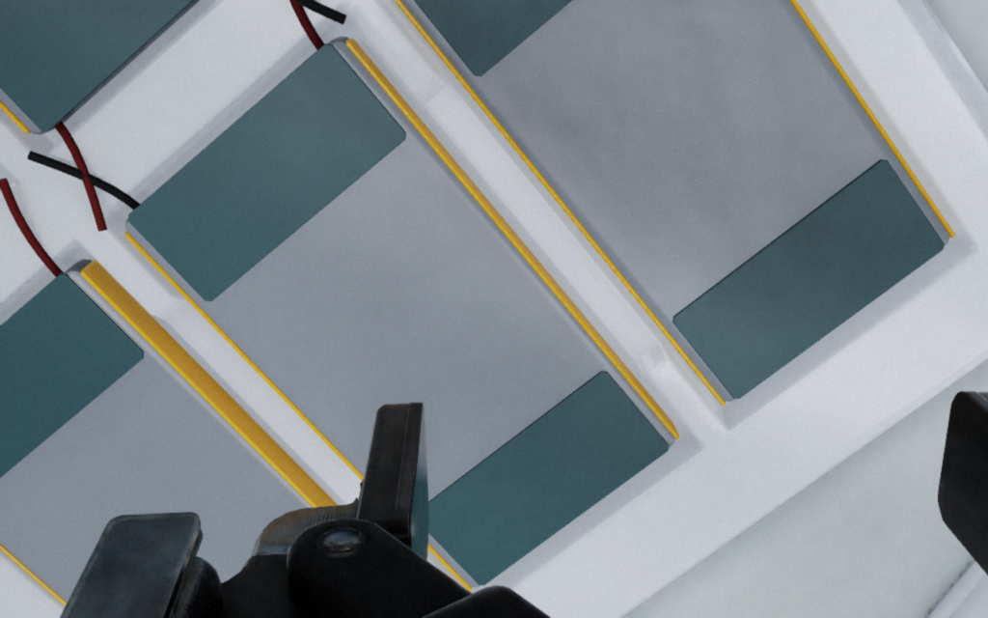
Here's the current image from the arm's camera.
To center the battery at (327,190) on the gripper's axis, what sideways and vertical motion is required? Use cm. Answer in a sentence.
The sideways and vertical offset from the gripper's axis to the battery at (327,190) is 6.3 cm to the left and 2.5 cm up.

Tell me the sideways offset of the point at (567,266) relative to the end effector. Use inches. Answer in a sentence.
Lining my fingers up with the point at (567,266) takes a sideways move of 0.4 in to the left.

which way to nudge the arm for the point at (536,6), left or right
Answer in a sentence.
Relative to the end effector, the point at (536,6) falls on the left.

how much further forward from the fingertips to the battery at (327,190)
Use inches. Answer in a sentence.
The approach depth from the fingertips to the battery at (327,190) is about 2.4 in.

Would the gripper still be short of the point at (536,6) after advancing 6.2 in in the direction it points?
no

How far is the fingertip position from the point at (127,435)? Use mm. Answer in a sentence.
The straight-line distance between the gripper tips and the point at (127,435) is 130 mm.

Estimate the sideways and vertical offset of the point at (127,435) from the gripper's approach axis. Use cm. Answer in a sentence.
To line the gripper up with the point at (127,435) in its own frame, it should move 11.1 cm to the left and 3.0 cm down.

